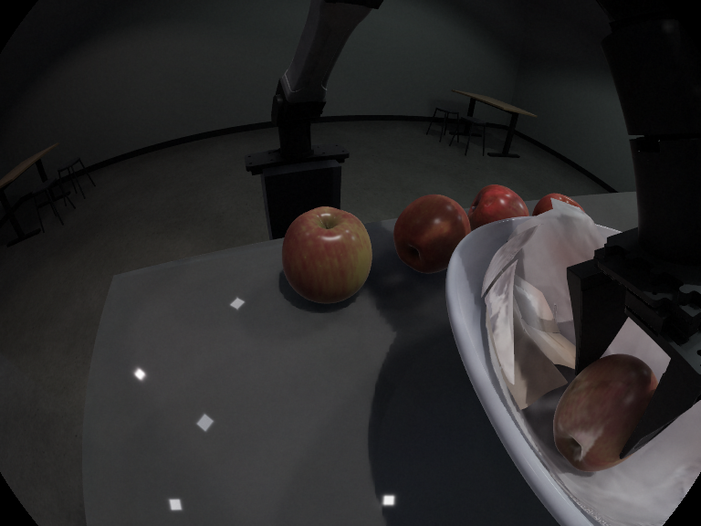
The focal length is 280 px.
Tell me if the red apple at (436,231) is beyond 10cm from the camera. (Y/N)
Y
closer one? the point at (485,331) / the point at (262,153)
point at (485,331)
From the camera's point of view, which is nearer: the point at (490,201) or the point at (327,207)?
point at (327,207)
At what distance from the camera does the point at (360,266) appear? Answer in centimeters. Digits only.
21.9
Say the depth of the point at (535,375). Answer in centimeters. Digits only.
14.0
